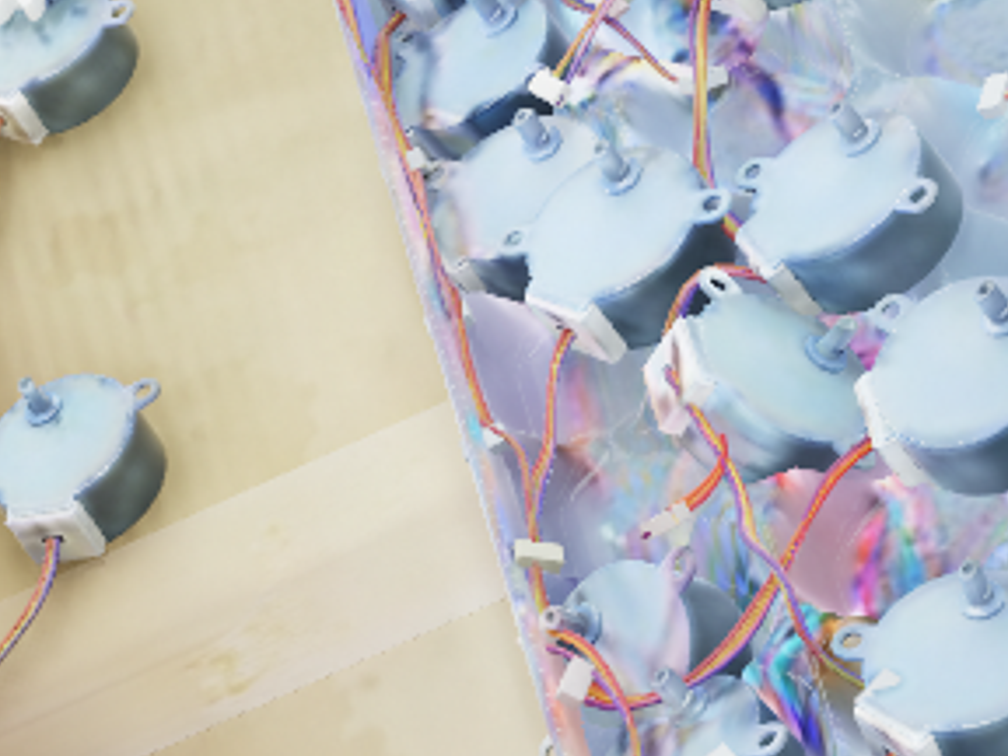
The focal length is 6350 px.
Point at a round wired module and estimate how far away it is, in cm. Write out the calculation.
Position in the image: (110, 456)
Endpoints: (24, 547), (120, 385)
Apparent size = √((120 − 24)² + (547 − 385)²) = 188 px
Physical size ≈ 4.1 cm
Distance = focal length × physical size / apparent size = 6350 × 4.1 / 188 = 138.5 cm
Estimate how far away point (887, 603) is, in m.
1.152
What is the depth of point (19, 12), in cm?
146.6
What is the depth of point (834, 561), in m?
1.165
